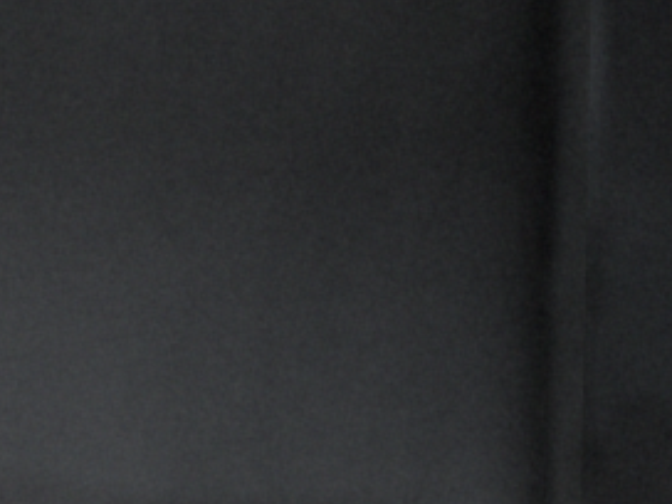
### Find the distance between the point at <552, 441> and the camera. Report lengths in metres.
0.129 m

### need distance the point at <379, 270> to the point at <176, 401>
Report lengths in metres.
0.018 m

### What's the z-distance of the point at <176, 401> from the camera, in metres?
0.131 m

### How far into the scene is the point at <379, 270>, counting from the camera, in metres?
0.132 m

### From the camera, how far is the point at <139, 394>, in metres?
0.131 m

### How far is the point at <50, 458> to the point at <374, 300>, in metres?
0.026 m

